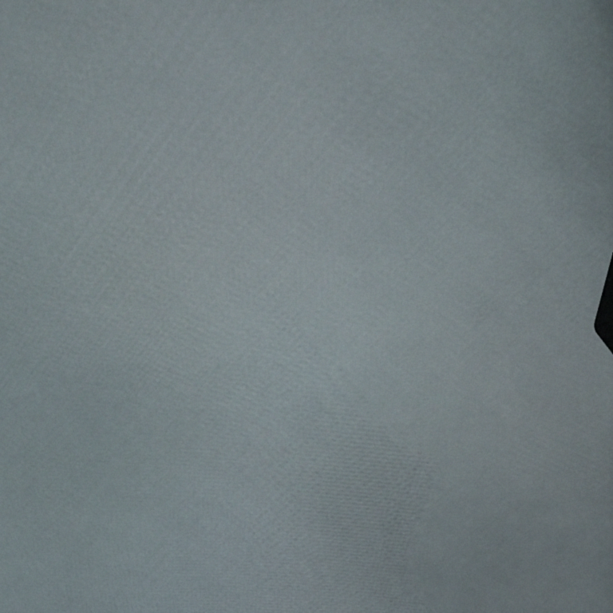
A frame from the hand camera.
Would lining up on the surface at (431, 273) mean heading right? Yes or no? Yes.
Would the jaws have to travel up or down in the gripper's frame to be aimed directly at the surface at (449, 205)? Go down.
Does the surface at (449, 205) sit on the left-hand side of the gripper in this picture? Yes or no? No.
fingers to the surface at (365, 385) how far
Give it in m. The surface at (365, 385) is 0.182 m away.
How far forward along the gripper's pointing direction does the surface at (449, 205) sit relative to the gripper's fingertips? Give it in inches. The surface at (449, 205): 5.4 in.
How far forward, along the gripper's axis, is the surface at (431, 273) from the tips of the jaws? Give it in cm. About 13.6 cm along the axis.
